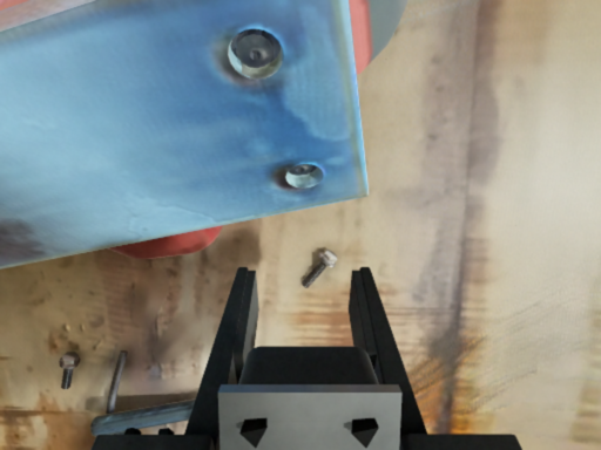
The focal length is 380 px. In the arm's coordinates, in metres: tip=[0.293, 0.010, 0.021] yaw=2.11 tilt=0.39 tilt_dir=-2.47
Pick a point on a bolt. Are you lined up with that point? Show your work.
Bolt: at (311, 277)
Spot straight below the gripper: (309, 243)
Gap right in the image ≈ 0.002 m
Gap up in the image ≈ -0.020 m
Image right, in the arm's axes = (cos(yaw), sin(yaw)) = (cos(2.11), sin(2.11)) = (-0.513, 0.858)
Image up, in the arm's axes = (-sin(yaw), cos(yaw)) = (-0.858, -0.513)
Move = gap right × image right + gap up × image up = 0.002 × (-0.513, 0.858) + (-0.020) × (-0.858, -0.513) = (0.016, 0.012) m
New position = tip + move = (0.293, 0.010) + (0.016, 0.012) = (0.309, 0.022) m
Length of the move = √(0.016² + 0.012²) = 0.02000 m
Lined up (within 0.02 m)? 0.02000 ≥ 0.02, so no
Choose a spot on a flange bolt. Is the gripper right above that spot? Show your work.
Flange bolt: at (74, 360)
Spot straight below the gripper: (309, 243)
Gap right in the image ≈ -0.157 m
Gap up in the image ≈ -0.081 m
Image right, in the arm's axes = (cos(yaw), sin(yaw)) = (cos(2.11), sin(2.11)) = (-0.513, 0.858)
Image up, in the arm's axes = (-sin(yaw), cos(yaw)) = (-0.858, -0.513)
Move = gap right × image right + gap up × image up = -0.157 × (-0.513, 0.858) + (-0.081) × (-0.858, -0.513) = (0.150, -0.093) m
New position = tip + move = (0.293, 0.010) + (0.150, -0.093) = (0.443, -0.083) m
Length of the move = √(0.150² + (-0.093)²) = 0.176 m
Lined up (within 0.02 m)? 0.176 ≥ 0.02, so no
